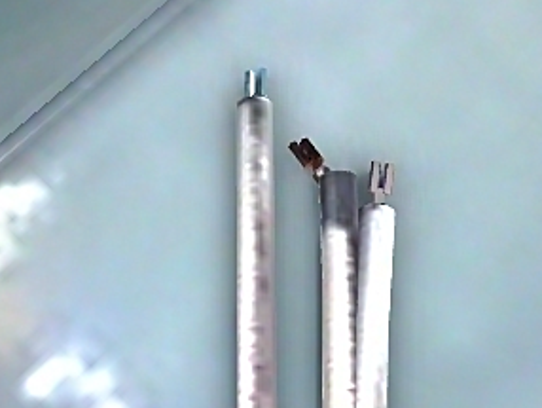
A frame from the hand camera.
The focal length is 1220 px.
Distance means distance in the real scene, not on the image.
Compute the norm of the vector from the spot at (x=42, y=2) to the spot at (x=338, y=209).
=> about 7.4 centimeters
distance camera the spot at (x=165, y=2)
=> about 28.4 centimeters
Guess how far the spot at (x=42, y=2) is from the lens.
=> about 24.6 centimeters
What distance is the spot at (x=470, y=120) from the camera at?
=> about 27.6 centimeters
